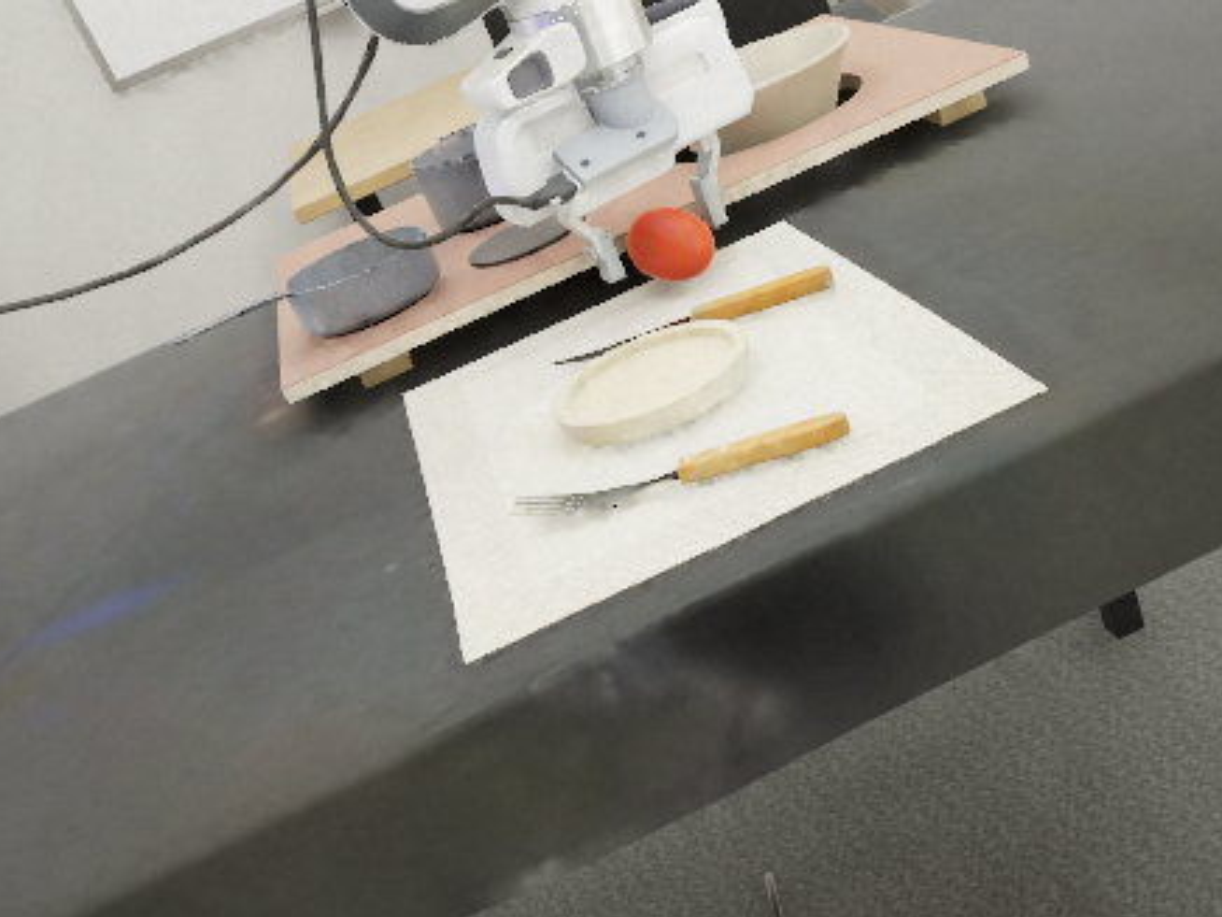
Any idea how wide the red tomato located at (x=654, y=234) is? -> Close to 63 millimeters.
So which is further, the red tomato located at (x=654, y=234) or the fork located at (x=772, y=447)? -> That would be the red tomato.
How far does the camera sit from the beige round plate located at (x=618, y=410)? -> Estimated at 875 millimeters.
